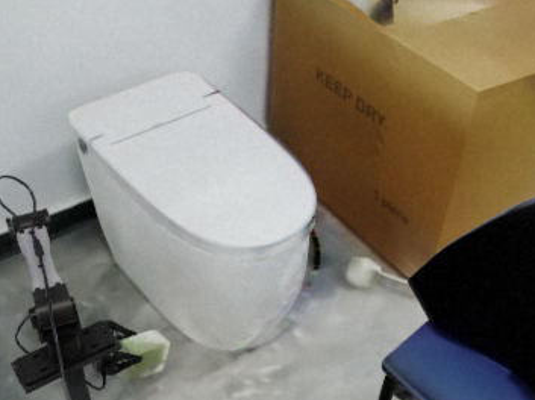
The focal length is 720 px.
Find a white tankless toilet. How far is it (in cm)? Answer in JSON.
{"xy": [202, 231], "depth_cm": 161.9}
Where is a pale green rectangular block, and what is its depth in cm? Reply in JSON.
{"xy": [147, 343], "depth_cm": 180.6}
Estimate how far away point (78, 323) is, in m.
1.410
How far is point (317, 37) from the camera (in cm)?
208.2
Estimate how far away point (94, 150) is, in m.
1.820
